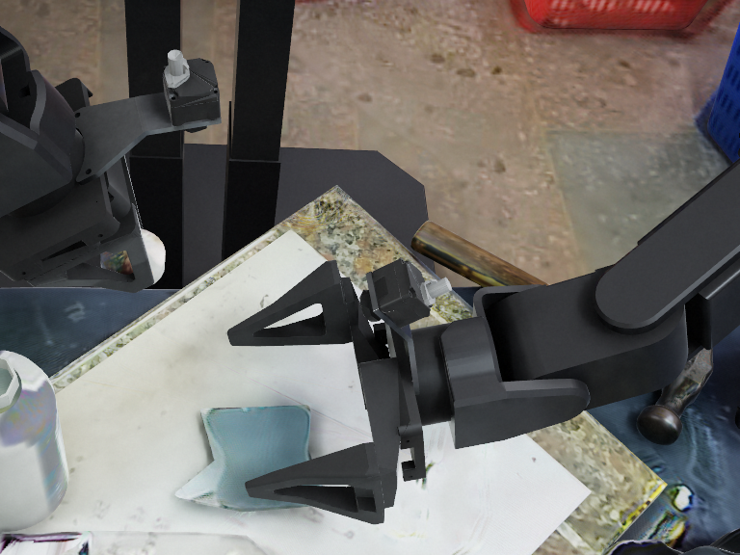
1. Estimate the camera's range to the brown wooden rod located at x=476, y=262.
around 86.5 cm
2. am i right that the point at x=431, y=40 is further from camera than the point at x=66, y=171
yep
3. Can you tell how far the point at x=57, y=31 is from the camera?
around 200.4 cm
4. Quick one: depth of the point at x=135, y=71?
around 100.3 cm
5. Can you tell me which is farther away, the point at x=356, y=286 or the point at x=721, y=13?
the point at x=721, y=13
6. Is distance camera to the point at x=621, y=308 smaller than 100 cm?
yep
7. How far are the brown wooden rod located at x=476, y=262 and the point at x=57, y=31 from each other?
around 136.6 cm
